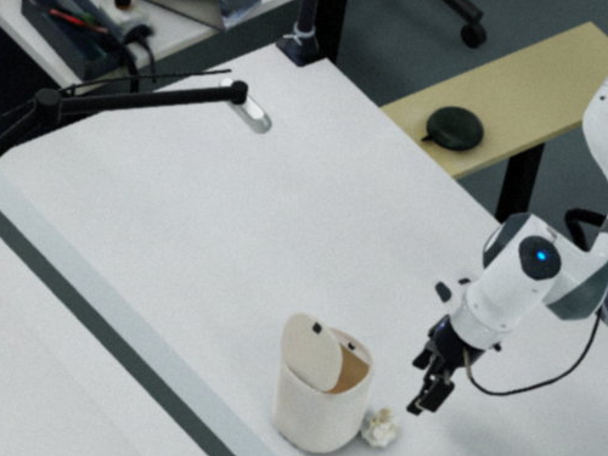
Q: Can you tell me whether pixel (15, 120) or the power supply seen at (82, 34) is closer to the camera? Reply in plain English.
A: The power supply seen at (82, 34) is nearer the lens.
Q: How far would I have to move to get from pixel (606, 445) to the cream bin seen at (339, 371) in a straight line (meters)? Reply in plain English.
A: 0.49 metres
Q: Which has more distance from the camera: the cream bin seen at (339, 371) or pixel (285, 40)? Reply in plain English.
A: pixel (285, 40)
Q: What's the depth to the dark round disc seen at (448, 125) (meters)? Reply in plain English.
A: 4.59 metres, roughly.
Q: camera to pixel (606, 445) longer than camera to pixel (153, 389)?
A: Yes
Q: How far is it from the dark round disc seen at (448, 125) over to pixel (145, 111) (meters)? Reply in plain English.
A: It's about 0.53 metres.
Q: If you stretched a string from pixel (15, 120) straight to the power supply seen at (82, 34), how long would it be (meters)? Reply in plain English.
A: Just about 0.99 metres.
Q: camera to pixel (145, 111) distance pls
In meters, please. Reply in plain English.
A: Depth: 4.47 metres.
